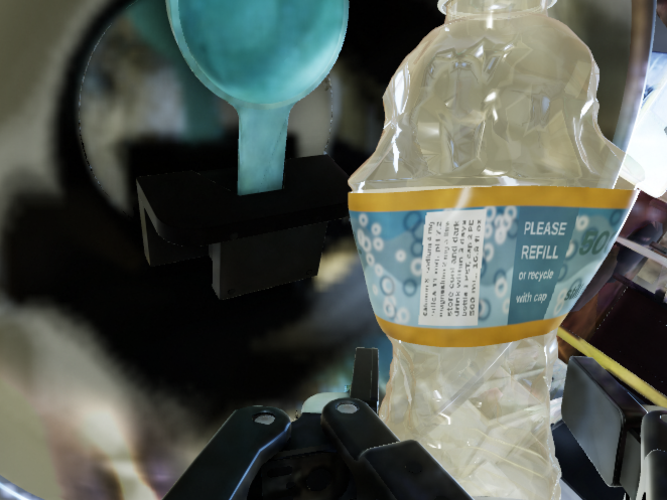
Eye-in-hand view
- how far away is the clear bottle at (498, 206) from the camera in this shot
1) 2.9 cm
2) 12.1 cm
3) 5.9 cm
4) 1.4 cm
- 2
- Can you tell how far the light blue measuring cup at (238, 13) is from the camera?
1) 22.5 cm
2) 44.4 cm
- 1
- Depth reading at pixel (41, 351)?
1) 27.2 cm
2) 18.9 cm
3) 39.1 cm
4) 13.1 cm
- 2
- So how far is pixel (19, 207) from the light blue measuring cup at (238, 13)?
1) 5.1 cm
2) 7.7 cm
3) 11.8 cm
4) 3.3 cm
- 3
